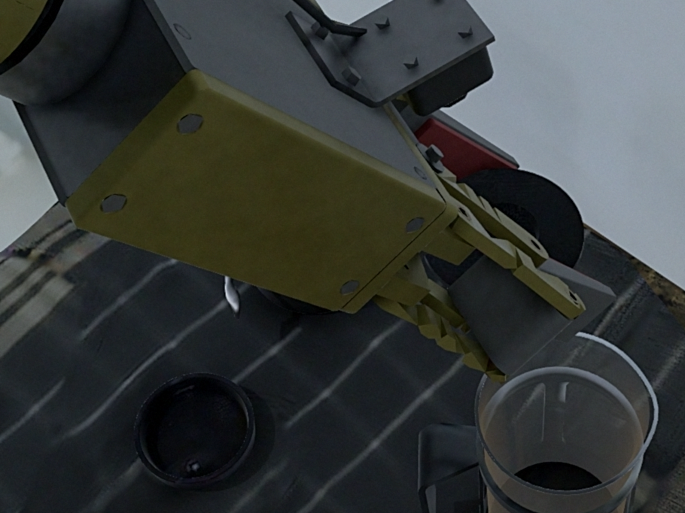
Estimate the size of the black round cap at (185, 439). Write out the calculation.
Physical size ≈ 6.0 cm
Endpoints: (152, 473), (239, 387)
Size in the image = √((239 - 152)² + (473 - 387)²) = 122 px
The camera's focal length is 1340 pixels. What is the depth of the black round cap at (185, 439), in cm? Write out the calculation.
Distance from the camera = focal length × physical size / size in the image = 1340 × 6.0 / 122 = 65.9 cm
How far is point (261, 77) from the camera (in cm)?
28.4
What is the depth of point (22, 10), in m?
0.248
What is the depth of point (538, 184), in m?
0.447
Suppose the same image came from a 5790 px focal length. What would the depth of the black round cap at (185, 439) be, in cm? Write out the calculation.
Distance from the camera = focal length × physical size / size in the image = 5790 × 6.0 / 122 = 284.8 cm
